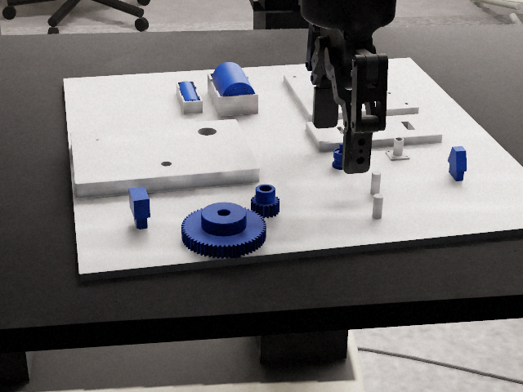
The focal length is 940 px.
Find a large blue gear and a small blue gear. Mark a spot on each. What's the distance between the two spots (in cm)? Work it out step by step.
Large blue gear: at (198, 235), depth ≈ 68.1 cm
Small blue gear: at (270, 202), depth ≈ 72.5 cm
Offset in the image plane ≈ 5.7 cm
Depth offset = 72.5 − 68.1 = 4.4 cm
Distance = √(offset in the image plane² + depth offset²) = √(5.7² + 4.4²) = 7.2 cm
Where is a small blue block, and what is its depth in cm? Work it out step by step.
Location: (140, 205)
Edge pixels: (138, 187), (141, 229)
Apparent size = √((141 − 138)² + (229 − 187)²) = 42 px
True size ≈ 3.2 cm
Depth = focal length × true size ÷ apparent size = 940 × 3.2 ÷ 42 = 71.6 cm
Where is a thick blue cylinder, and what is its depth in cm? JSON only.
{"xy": [225, 78], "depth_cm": 90.6}
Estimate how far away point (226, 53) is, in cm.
107.9
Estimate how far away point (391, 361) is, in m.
1.980
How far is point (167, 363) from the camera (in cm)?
149.6
